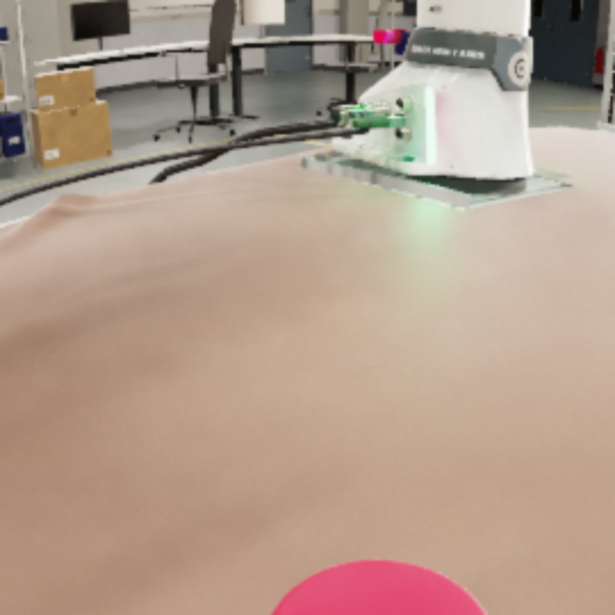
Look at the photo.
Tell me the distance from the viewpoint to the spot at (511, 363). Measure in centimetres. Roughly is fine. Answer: ~34 cm
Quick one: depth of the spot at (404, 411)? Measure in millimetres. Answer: ~300 mm
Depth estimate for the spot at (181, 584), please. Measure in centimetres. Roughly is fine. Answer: ~21 cm
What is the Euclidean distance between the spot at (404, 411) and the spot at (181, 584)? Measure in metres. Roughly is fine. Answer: ~0.13 m
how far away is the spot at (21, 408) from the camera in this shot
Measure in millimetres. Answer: ~306 mm
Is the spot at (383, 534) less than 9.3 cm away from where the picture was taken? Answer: no
